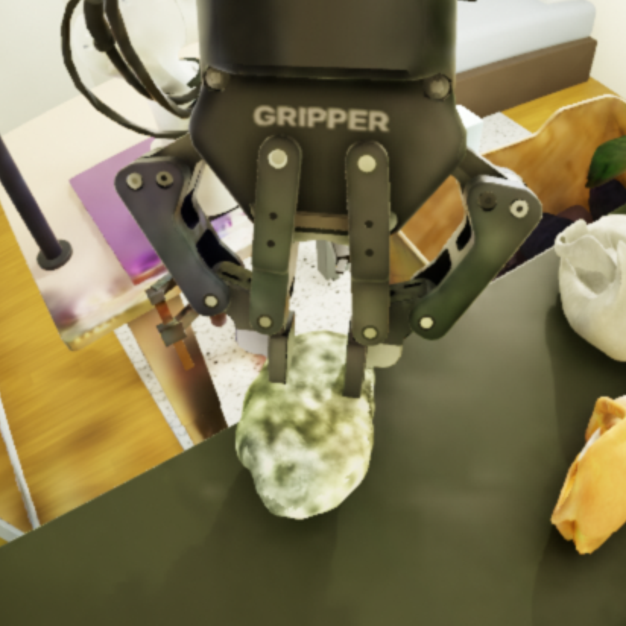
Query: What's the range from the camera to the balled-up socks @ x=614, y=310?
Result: The depth is 22.5 cm.
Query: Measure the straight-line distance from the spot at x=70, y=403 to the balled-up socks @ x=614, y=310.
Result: approx 198.4 cm
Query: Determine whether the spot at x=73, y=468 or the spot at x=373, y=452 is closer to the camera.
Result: Going with the spot at x=373, y=452.
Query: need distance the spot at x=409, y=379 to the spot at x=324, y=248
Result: My estimate is 176.4 cm.
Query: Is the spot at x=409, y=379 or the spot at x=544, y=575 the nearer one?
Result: The spot at x=544, y=575 is closer to the camera.
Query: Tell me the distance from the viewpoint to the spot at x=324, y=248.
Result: Roughly 199.3 cm from the viewpoint.
